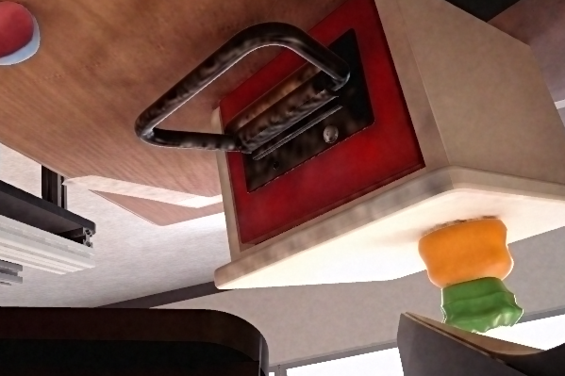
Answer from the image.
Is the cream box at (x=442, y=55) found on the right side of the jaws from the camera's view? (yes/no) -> yes
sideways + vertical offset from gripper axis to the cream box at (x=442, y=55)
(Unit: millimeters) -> You'd move 67 millimeters to the right and 41 millimeters up.
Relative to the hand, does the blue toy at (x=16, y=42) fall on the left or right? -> Left for the blue toy at (x=16, y=42).
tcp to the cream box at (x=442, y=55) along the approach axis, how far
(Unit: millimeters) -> That'd be 104 millimeters.
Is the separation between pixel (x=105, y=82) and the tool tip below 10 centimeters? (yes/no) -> no
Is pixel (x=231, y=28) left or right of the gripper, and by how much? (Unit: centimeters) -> Maybe 2.3 centimeters to the left.
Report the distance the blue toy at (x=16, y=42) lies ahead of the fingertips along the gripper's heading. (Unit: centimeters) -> 9.0 centimeters in the pointing direction.
